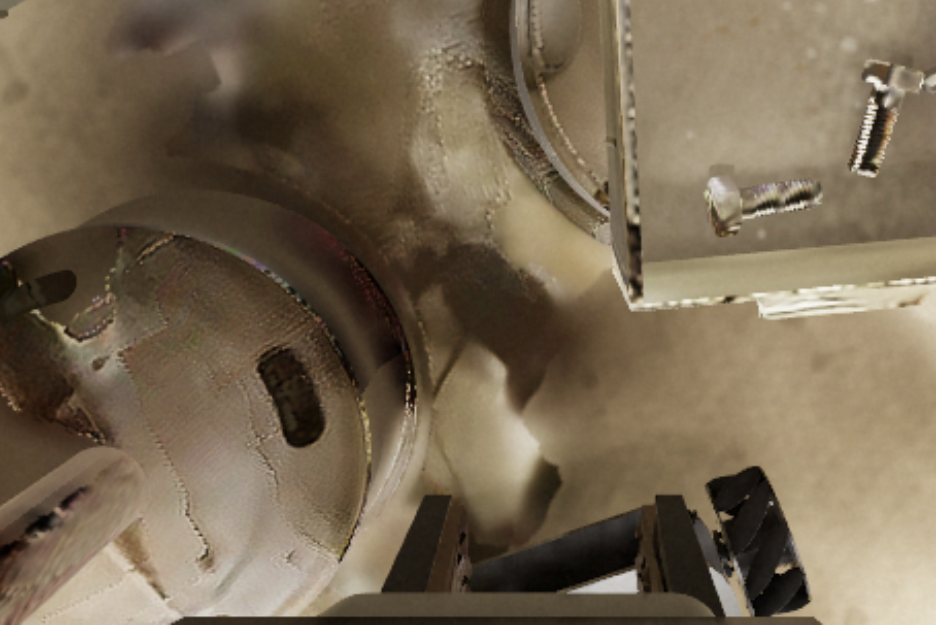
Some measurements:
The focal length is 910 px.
offset to the steel bolt seen at (751, 203), gripper frame = right: 5.6 cm, up: 3.1 cm and forward: 14.7 cm
alignment offset from the gripper axis to point (644, 225) = right: 2.5 cm and up: 2.2 cm
point (891, 201) lateral offset from jaws = right: 10.3 cm
move to point (648, 133) in tool frame = right: 2.6 cm, up: 5.1 cm and forward: 16.1 cm
